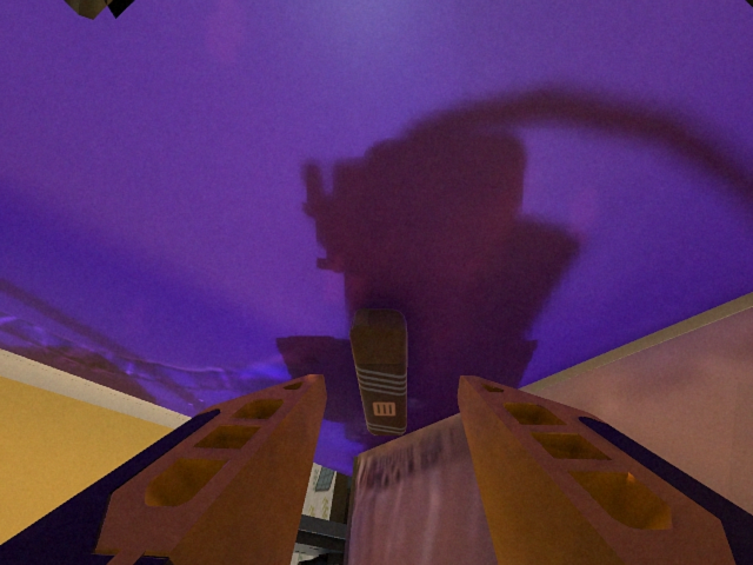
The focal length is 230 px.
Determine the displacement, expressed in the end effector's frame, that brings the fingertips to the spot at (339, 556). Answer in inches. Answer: 2.1 inches left; 13.4 inches down; 2.4 inches forward
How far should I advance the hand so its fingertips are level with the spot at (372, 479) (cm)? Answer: Roughly 1.8 centimetres
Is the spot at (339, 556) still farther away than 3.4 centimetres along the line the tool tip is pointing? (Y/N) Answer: Y
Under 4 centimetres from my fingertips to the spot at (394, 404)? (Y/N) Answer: Y
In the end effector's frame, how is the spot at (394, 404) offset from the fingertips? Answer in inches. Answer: 0.1 inches right; 0.7 inches down; 0.2 inches forward
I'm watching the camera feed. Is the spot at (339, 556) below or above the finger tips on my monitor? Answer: Below
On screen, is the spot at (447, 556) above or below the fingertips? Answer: Below
